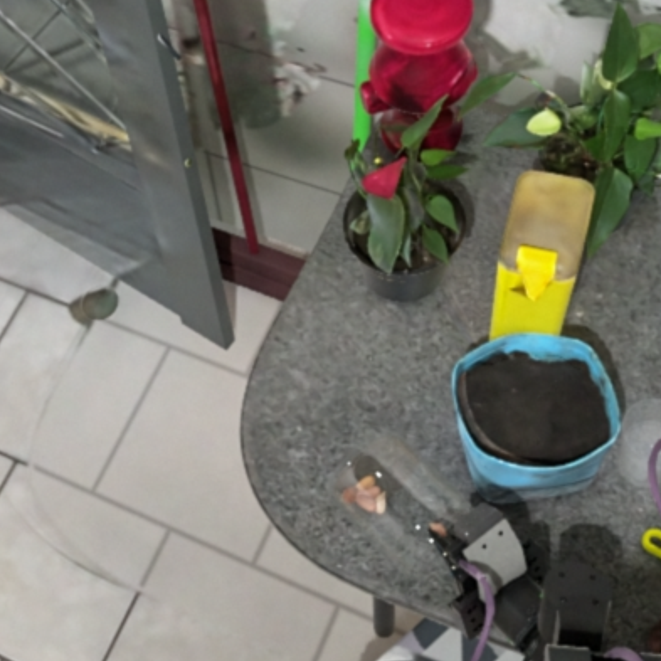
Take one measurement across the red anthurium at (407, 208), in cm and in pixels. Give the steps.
Actual size ≈ 21.6 cm
Opposite edges: (407, 117), (407, 302)
Apparent size = 302 − 117 = 185 px
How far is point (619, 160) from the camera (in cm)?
144.2
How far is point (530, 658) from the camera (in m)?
1.128
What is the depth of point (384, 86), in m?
1.498
